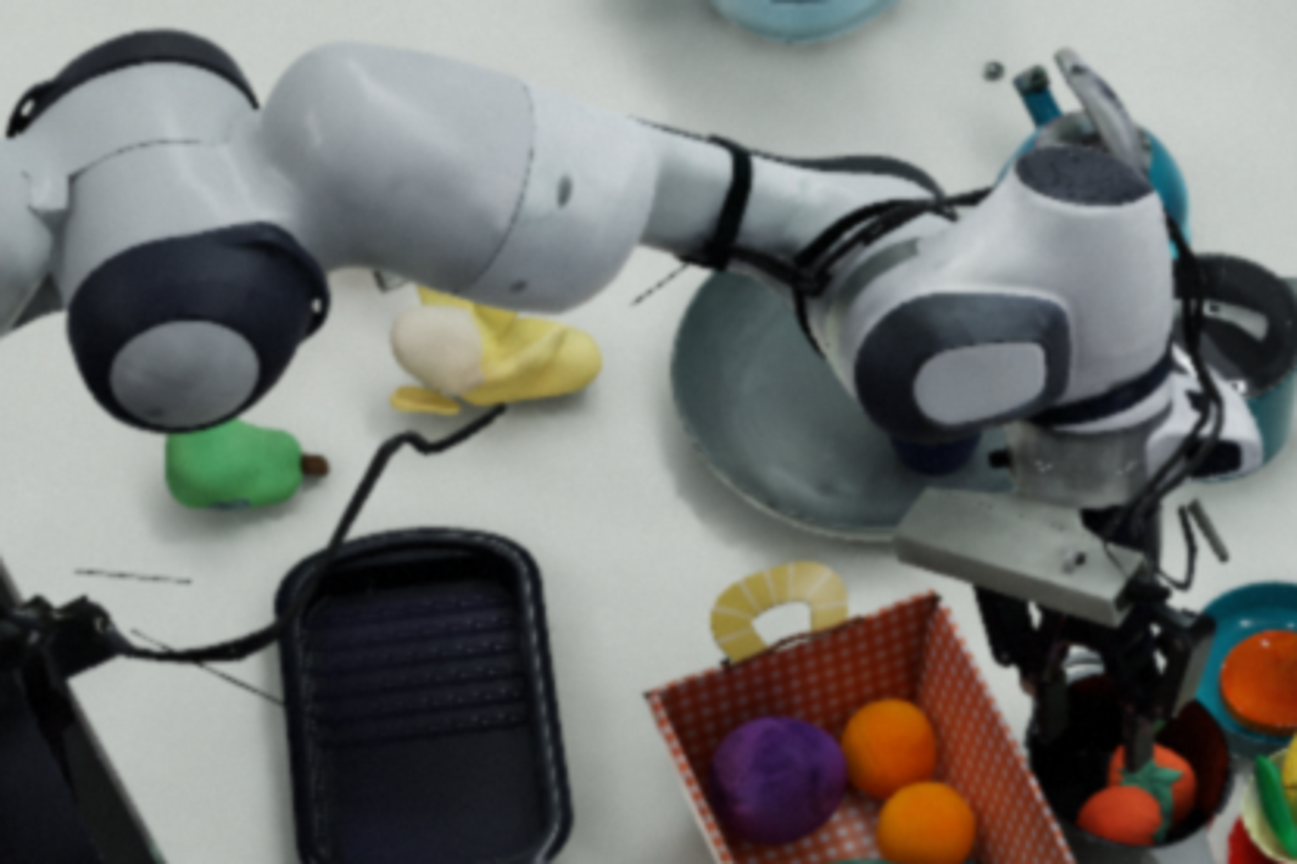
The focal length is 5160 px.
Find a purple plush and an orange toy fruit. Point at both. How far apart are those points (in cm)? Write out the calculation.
Purple plush: pixel (784, 771), depth ≈ 283.5 cm
Orange toy fruit: pixel (883, 737), depth ≈ 288.9 cm
Offset in the image plane ≈ 5.7 cm
Depth offset = 288.9 - 283.5 = 5.4 cm
Total distance = sqrt(offset in the image plane^2 + depth offset^2) = sqrt(5.7^2 + 5.4^2) = 7.9 cm
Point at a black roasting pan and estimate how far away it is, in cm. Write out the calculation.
Pixel: (438, 806)
Edges: (287, 731), (557, 697)
Apparent size = sqrt((557 - 287)^2 + (731 - 697)^2) = 272 px
Real size ≈ 15.4 cm
Depth = focal length * real size / apparent size = 5160 * 15.4 / 272 = 292.1 cm
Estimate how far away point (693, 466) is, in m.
3.072
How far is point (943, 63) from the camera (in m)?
3.265
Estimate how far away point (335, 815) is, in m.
2.918
